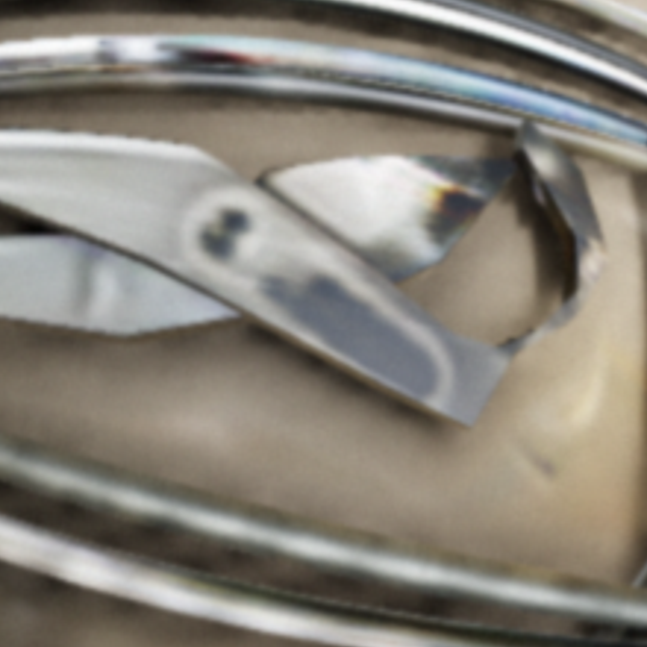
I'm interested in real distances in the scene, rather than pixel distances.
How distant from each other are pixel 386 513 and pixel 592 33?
0.124 meters

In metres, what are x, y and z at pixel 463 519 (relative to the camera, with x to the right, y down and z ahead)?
(0.024, 0.031, 0.087)

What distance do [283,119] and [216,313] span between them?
0.133ft

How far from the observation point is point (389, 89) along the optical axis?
9.6 centimetres

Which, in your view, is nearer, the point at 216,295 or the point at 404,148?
the point at 216,295

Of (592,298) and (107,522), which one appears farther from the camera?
(592,298)

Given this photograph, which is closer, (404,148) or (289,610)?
(289,610)

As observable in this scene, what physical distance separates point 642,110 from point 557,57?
0.104ft

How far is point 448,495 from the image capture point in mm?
87

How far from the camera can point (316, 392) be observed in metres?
0.087

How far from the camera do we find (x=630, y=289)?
10.4 cm

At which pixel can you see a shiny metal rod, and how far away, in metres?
[230, 86], 0.092 metres

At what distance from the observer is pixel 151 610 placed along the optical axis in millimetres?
75

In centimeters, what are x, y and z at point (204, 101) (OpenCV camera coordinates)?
(-2.0, -4.1, 9.7)

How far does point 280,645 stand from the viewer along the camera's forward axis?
0.253 feet

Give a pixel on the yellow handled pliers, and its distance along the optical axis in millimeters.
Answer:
[204, 222], 80 millimeters

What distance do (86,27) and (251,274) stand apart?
0.067 meters

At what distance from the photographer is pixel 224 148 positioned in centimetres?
9.5

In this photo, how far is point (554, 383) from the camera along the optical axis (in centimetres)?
9.6
